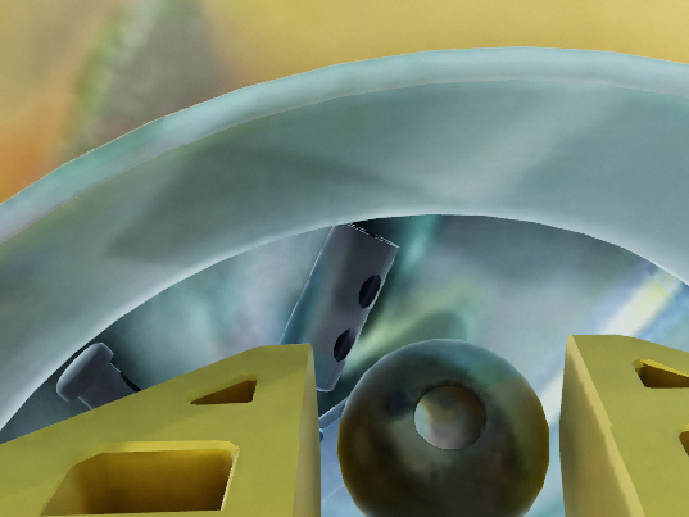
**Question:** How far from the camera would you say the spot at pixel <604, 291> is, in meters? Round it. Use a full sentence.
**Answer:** The spot at pixel <604, 291> has a depth from the camera of 0.14 meters.

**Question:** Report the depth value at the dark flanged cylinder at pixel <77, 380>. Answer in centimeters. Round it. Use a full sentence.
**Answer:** The dark flanged cylinder at pixel <77, 380> has a depth from the camera of 13 centimeters.

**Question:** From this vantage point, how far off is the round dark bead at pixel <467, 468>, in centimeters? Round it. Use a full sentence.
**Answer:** Looking through the camera, the round dark bead at pixel <467, 468> is about 9 centimeters away.

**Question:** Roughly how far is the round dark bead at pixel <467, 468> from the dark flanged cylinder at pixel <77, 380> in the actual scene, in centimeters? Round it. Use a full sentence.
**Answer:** Going straight from the round dark bead at pixel <467, 468> to the dark flanged cylinder at pixel <77, 380> covers 5 centimeters.

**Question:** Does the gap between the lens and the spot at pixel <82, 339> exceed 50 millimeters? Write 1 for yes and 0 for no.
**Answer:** 1

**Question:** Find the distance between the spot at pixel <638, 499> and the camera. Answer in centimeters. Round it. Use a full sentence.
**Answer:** The estimated depth of the spot at pixel <638, 499> from the camera is 7 centimeters.

